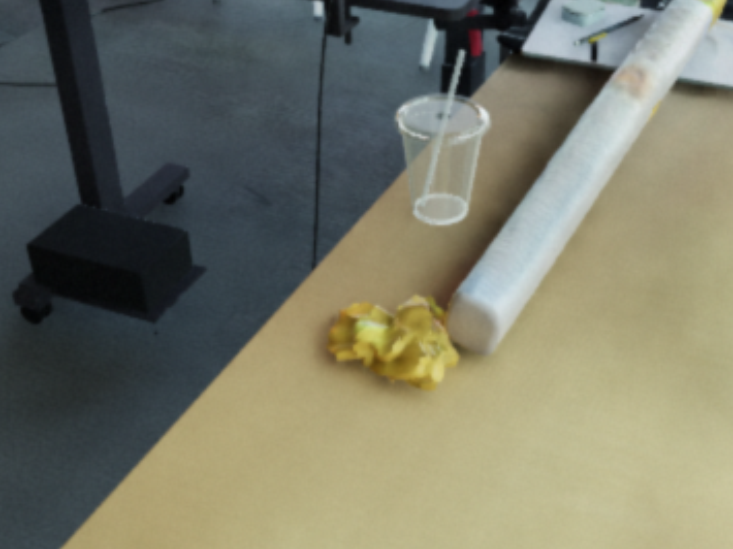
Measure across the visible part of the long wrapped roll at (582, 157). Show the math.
True size: about 6.3 cm
Edge pixels: (562, 144), (611, 177)
Size in pixels = sqrt((611 - 562)^2 + (177 - 144)^2) = 59 px
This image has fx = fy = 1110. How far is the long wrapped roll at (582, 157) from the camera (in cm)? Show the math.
Distance from the camera = focal length * true size / size in pixels = 1110 * 6.3 / 59 = 118.5 cm
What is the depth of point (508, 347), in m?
0.988
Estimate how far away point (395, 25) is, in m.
3.368
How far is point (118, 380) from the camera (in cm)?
201.9
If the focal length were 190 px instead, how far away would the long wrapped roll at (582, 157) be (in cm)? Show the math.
Distance from the camera = focal length * true size / size in pixels = 190 * 6.3 / 59 = 20.3 cm
